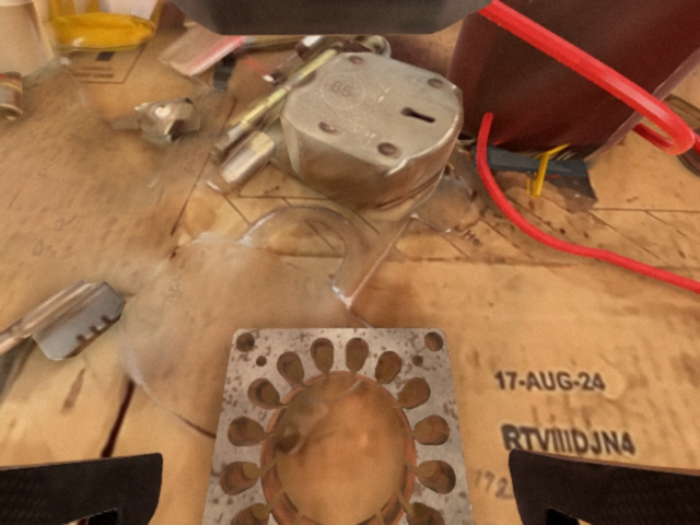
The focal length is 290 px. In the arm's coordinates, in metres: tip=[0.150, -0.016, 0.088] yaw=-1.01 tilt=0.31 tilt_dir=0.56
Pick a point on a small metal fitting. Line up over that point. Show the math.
Small metal fitting: at (176, 113)
Spot straight below the gripper: (339, 459)
Gap right in the image ≈ -0.089 m
Gap up in the image ≈ 0.155 m
Image right, in the arm's axes = (cos(yaw), sin(yaw)) = (cos(-1.01), sin(-1.01)) = (0.532, -0.847)
Image up, in the arm's axes = (-sin(yaw), cos(yaw)) = (0.847, 0.532)
Move = gap right · image right + gap up · image up = -0.089 · (0.532, -0.847) + 0.155 · (0.847, 0.532) = (0.084, 0.158) m
New position = tip + move = (0.150, -0.016) + (0.084, 0.158) = (0.234, 0.142) m
Distance to move = √(0.084² + 0.158²) = 0.179 m
Lined up already (within 0.02 m)? 0.179 ≥ 0.02, so no
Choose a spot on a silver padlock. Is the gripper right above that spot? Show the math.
Silver padlock: at (364, 137)
Spot straight below the gripper: (339, 459)
Gap right in the image ≈ 0.010 m
Gap up in the image ≈ 0.113 m
Image right, in the arm's axes = (cos(yaw), sin(yaw)) = (cos(-1.01), sin(-1.01)) = (0.532, -0.847)
Image up, in the arm's axes = (-sin(yaw), cos(yaw)) = (0.847, 0.532)
Move = gap right · image right + gap up · image up = 0.010 · (0.532, -0.847) + 0.113 · (0.847, 0.532) = (0.101, 0.052) m
New position = tip + move = (0.150, -0.016) + (0.101, 0.052) = (0.251, 0.036) m
Distance to move = √(0.101² + 0.052²) = 0.114 m
Lined up (within 0.02 m)? 0.114 ≥ 0.02, so no
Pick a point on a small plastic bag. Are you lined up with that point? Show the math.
Small plastic bag: at (205, 50)
Spot straight below the gripper: (339, 459)
Gap right in the image ≈ -0.090 m
Gap up in the image ≈ 0.221 m
Image right, in the arm's axes = (cos(yaw), sin(yaw)) = (cos(-1.01), sin(-1.01)) = (0.532, -0.847)
Image up, in the arm's axes = (-sin(yaw), cos(yaw)) = (0.847, 0.532)
Move = gap right · image right + gap up · image up = -0.090 · (0.532, -0.847) + 0.221 · (0.847, 0.532) = (0.139, 0.194) m
New position = tip + move = (0.150, -0.016) + (0.139, 0.194) = (0.289, 0.178) m
Distance to move = √(0.139² + 0.194²) = 0.239 m
Lined up (within 0.02 m)? 0.239 ≥ 0.02, so no
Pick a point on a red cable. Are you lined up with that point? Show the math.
Red cable: at (504, 207)
Spot straight below the gripper: (339, 459)
Gap right in the image ≈ 0.073 m
Gap up in the image ≈ 0.097 m
Image right, in the arm's axes = (cos(yaw), sin(yaw)) = (cos(-1.01), sin(-1.01)) = (0.532, -0.847)
Image up, in the arm's axes = (-sin(yaw), cos(yaw)) = (0.847, 0.532)
Move = gap right · image right + gap up · image up = 0.073 · (0.532, -0.847) + 0.097 · (0.847, 0.532) = (0.121, -0.010) m
New position = tip + move = (0.150, -0.016) + (0.121, -0.010) = (0.271, -0.026) m
Distance to move = √(0.121² + (-0.010)²) = 0.121 m
Lined up (within 0.02 m)? 0.121 ≥ 0.02, so no
